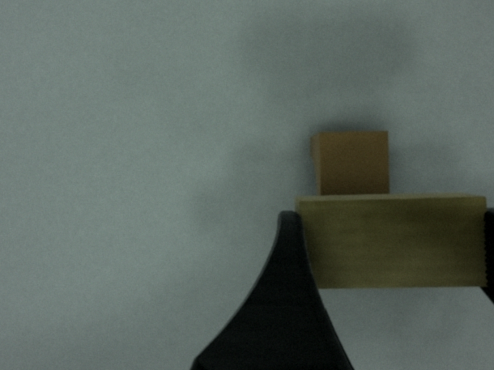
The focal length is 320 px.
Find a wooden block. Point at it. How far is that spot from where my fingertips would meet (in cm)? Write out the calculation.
Where the fingertips would meet: pixel (381, 230), depth ≈ 10.9 cm
Wooden block: pixel (359, 250), depth ≈ 10.1 cm
Forward = object depth - fingertip depth = 10.1 - 10.9 = -0.8 cm
Right of the fingertips ≈ -1.1 cm
Down from the fingertips ≈ 0.4 cm
Straight-line distance = sqrt(forward^2 + right^2 + down^2) = sqrt((-0.8)^2 + (-1.1)^2 + 0.4^2) = 1.4 cm
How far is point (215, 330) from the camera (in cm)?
16.2
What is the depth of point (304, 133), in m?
0.16
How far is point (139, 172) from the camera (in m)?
0.17
